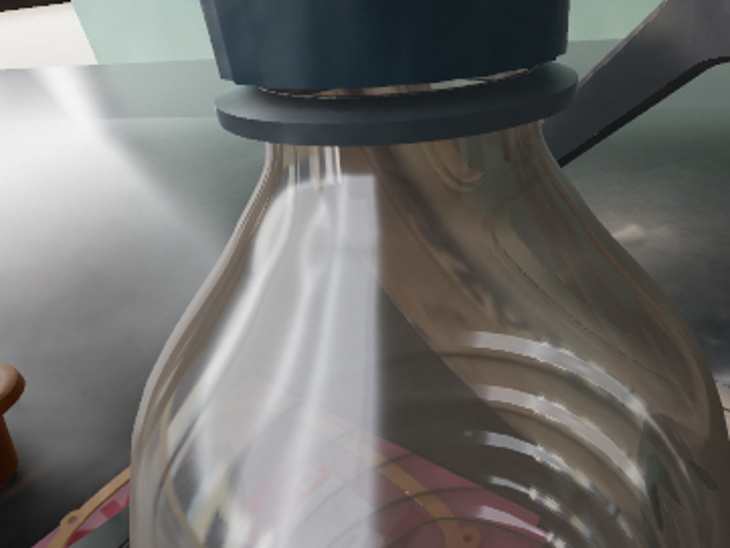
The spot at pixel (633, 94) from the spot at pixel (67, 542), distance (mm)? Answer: 399 mm or so.
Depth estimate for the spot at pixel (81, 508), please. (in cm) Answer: The camera is 36.5 cm from the spot at pixel (81, 508).
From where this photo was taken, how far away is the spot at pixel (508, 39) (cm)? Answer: Close to 3.4 cm.
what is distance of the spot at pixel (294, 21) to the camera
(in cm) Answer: About 3.4 cm.
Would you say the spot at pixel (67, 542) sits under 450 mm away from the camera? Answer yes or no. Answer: Yes.
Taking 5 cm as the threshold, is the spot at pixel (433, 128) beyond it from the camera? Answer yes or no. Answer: No.
